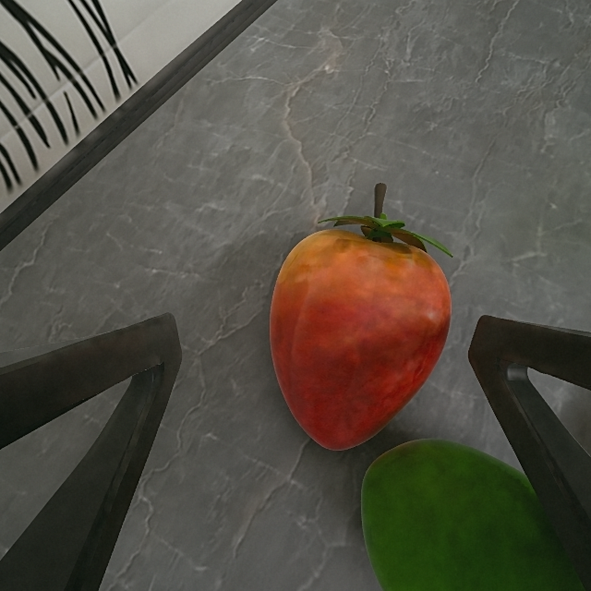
How far does the camera sit from the red strawberry at (373, 295) (metres)?

About 0.082 meters.

Which lies at a shorter distance from the camera: the point at (121, 339) or the point at (206, 554)?

The point at (121, 339).

Tell me the distance from the camera to the point at (32, 495). Give it in metres.

About 0.121 meters.

From this vantage point, how far off is the point at (355, 438) (metres)?

About 0.102 meters.

